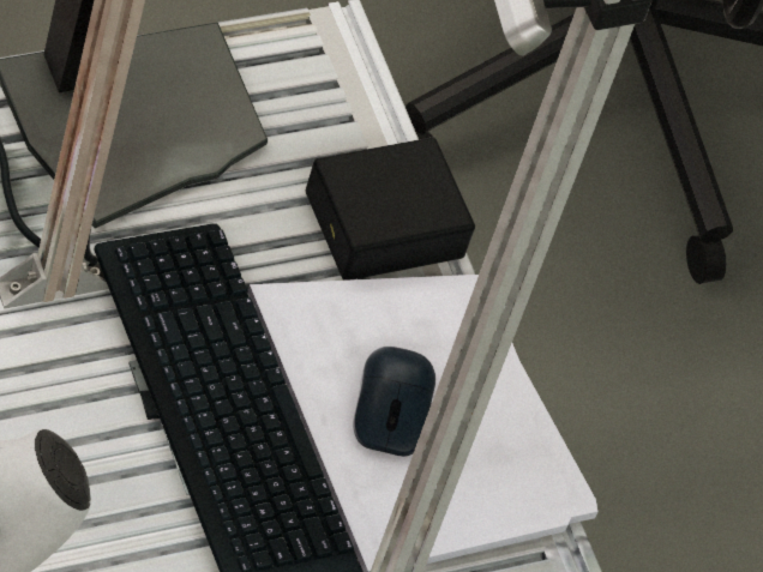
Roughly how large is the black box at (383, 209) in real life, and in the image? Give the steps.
Real size ≈ 13.0 cm
Opposite edges: (318, 222), (461, 194)
Apparent size = √((461 - 318)² + (222 - 194)²) = 146 px
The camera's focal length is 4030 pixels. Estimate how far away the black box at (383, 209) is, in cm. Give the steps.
Depth = focal length · real size / apparent size = 4030 · 13.0 / 146 = 358.8 cm
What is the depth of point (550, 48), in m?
4.62
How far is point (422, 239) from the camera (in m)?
3.55
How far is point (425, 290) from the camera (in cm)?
356.4
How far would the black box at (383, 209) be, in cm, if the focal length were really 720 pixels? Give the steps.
Depth = focal length · real size / apparent size = 720 · 13.0 / 146 = 64.1 cm
